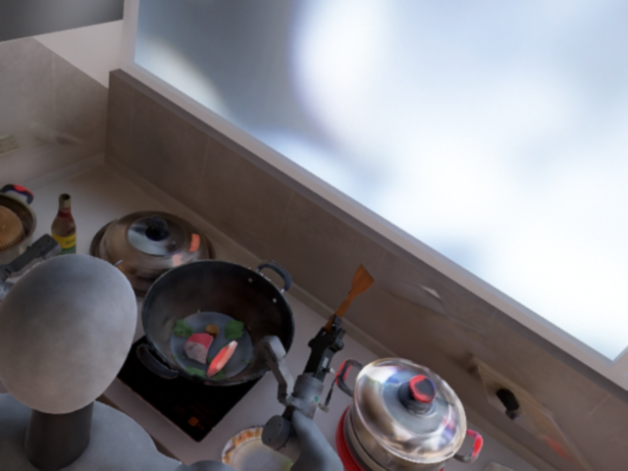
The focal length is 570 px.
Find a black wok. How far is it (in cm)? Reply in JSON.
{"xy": [256, 304], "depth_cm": 146.3}
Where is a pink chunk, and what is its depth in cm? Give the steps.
Position in the image: (198, 344)
Opposite edges: (193, 359), (201, 333)
Size in pixels = sqrt((201 - 193)^2 + (359 - 333)^2) = 27 px
True size ≈ 6.2 cm
Depth = focal length * true size / size in pixels = 570 * 6.2 / 27 = 130.9 cm
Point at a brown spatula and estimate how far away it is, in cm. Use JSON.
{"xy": [365, 279], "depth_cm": 129.7}
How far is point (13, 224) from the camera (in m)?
1.50
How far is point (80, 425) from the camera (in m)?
0.74
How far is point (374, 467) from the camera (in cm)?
124.1
